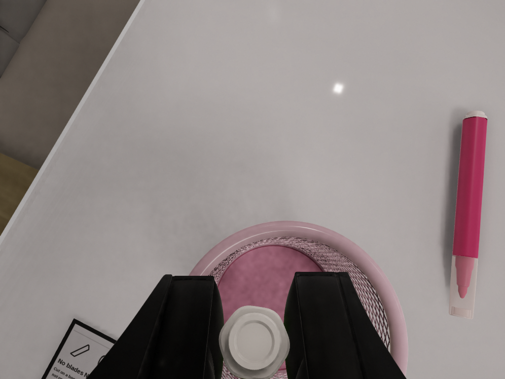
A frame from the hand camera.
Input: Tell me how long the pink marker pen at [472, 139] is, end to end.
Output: 3.7 inches
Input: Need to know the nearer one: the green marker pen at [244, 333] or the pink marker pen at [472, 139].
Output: the green marker pen
